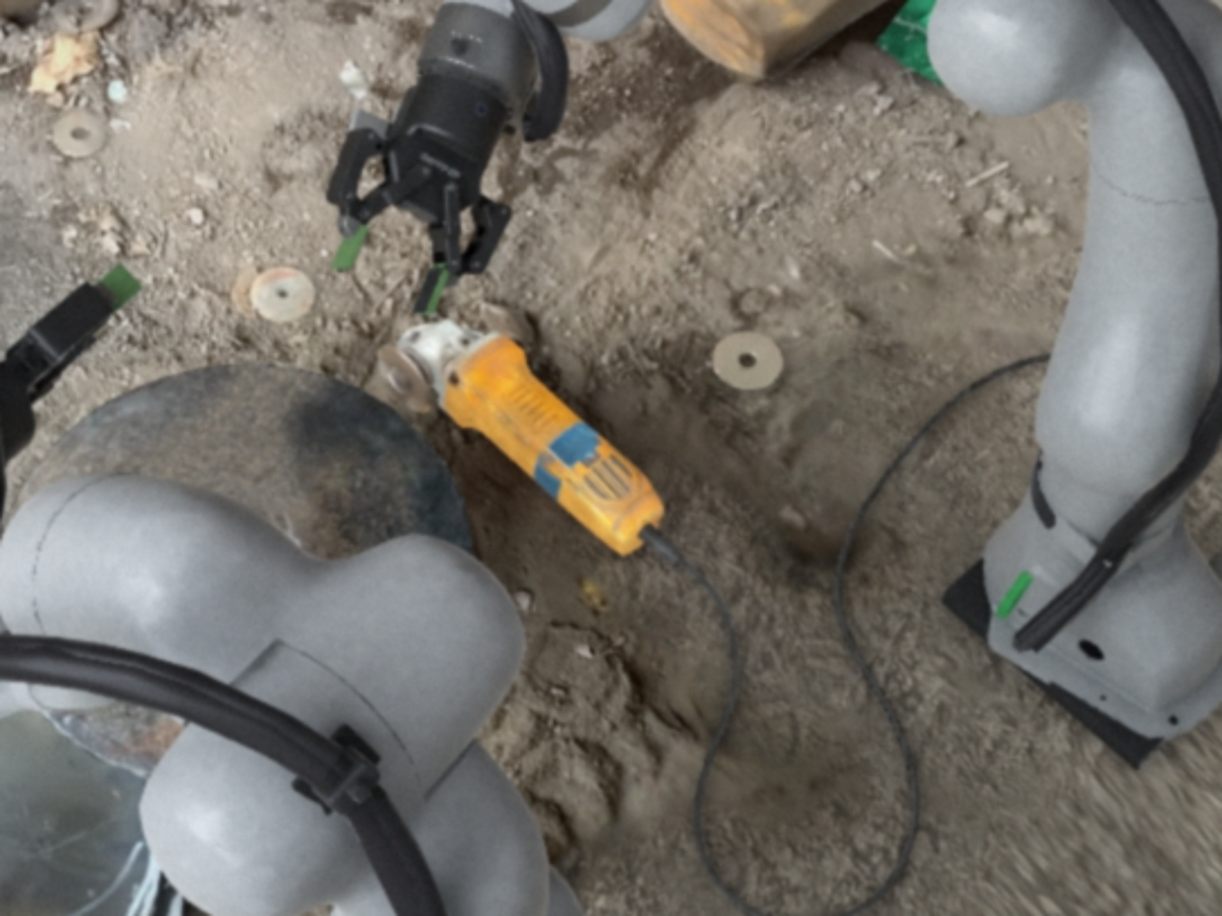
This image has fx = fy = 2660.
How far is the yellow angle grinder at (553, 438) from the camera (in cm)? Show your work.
Real size ≈ 27.0 cm
Endpoints: (404, 335), (663, 514)
Size in pixels = sqrt((663 - 404)^2 + (514 - 335)^2) = 315 px
Distance from the camera = focal length * real size / size in pixels = 2660 * 27.0 / 315 = 228.0 cm
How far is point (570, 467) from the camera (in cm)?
216.7
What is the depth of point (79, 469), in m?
2.119
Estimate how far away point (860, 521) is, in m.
2.213
